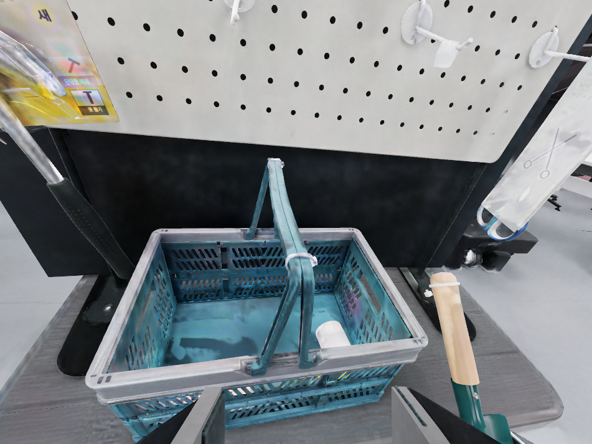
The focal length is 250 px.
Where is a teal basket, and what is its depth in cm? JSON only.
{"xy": [227, 329], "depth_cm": 38.7}
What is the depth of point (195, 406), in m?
0.081
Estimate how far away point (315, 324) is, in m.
0.414
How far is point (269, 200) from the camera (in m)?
0.407
